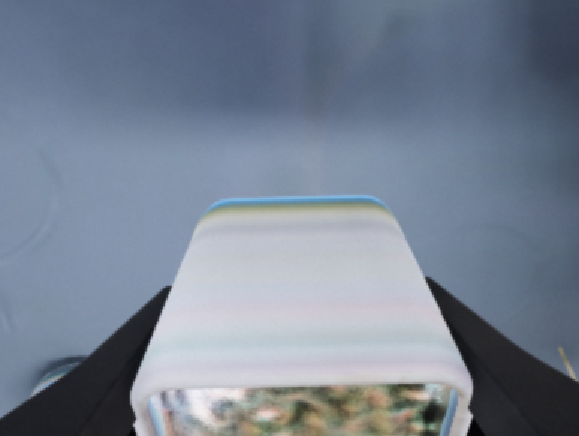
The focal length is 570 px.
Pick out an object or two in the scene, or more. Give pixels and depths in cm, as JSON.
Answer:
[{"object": "square white pot", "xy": [285, 309], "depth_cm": 8.7}]

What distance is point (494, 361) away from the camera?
0.250 ft

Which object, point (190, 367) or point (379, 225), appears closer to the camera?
point (190, 367)

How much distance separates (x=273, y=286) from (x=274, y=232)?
0.014 metres

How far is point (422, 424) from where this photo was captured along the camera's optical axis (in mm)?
93

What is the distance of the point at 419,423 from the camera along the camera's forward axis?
0.093 metres

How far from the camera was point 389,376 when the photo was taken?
78 mm

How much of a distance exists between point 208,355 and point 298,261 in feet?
0.076

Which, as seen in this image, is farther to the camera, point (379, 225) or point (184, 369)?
point (379, 225)

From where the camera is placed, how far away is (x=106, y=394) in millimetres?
73

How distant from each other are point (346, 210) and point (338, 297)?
0.023 meters

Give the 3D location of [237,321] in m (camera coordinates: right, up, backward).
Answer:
(-0.008, -0.015, -0.086)

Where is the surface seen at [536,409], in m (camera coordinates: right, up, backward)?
(0.027, -0.021, -0.065)

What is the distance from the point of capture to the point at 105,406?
72 mm

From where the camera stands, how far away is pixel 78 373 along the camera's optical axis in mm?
78

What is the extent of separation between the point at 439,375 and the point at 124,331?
0.155 ft

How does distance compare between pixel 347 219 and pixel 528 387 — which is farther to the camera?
pixel 347 219

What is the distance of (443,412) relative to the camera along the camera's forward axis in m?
0.090
